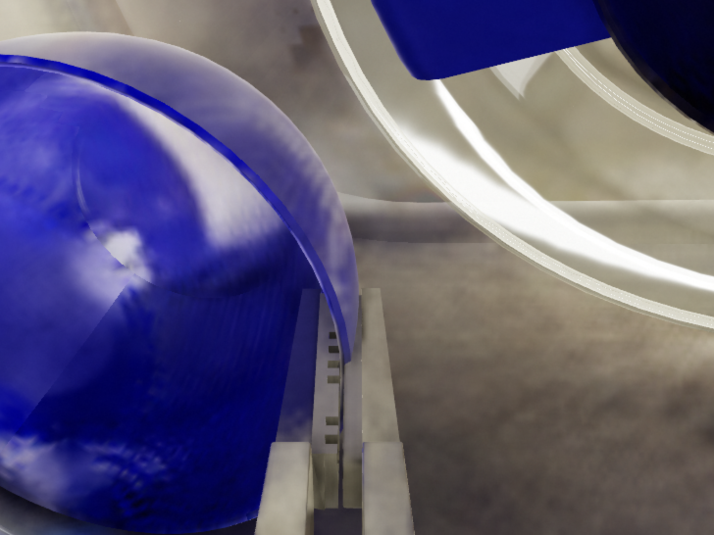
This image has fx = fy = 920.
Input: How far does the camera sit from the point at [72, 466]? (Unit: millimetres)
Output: ~207 mm
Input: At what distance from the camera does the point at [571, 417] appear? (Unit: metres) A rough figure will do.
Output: ~0.22 m
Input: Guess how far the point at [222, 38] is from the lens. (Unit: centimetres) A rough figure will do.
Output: ~23 cm
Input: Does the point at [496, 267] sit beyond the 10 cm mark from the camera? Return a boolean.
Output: true
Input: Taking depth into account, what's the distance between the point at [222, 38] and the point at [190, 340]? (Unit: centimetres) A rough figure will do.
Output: ~8 cm
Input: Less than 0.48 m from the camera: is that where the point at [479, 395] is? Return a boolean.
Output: true
